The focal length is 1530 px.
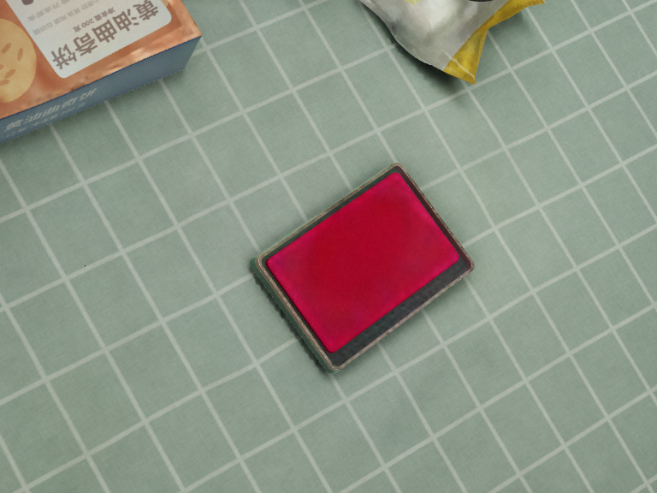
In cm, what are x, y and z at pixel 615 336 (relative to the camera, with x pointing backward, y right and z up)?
(-99.9, 18.7, -5.9)

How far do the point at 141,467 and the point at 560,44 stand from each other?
0.42m

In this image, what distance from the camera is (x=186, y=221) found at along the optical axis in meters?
0.92

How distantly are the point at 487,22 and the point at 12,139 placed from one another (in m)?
0.32

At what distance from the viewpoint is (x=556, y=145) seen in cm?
103.0

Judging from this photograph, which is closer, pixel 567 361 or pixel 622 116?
pixel 567 361

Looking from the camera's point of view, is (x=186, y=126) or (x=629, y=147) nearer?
(x=186, y=126)

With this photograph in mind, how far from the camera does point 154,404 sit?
2.875 feet

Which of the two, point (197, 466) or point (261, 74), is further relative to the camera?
point (261, 74)

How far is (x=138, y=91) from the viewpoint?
0.93 m

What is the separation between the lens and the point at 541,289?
990 mm

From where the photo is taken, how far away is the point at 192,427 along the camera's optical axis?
2.886 ft

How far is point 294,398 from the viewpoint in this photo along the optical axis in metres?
0.91

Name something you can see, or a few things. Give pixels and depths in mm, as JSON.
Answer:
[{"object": "flat red rectangular box", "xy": [328, 283], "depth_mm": 924}]

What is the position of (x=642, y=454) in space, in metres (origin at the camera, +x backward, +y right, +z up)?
(-0.978, 0.200, -0.133)

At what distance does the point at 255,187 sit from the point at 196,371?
12.4 cm

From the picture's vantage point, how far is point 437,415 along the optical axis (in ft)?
3.07

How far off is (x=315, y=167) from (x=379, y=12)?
0.397 feet
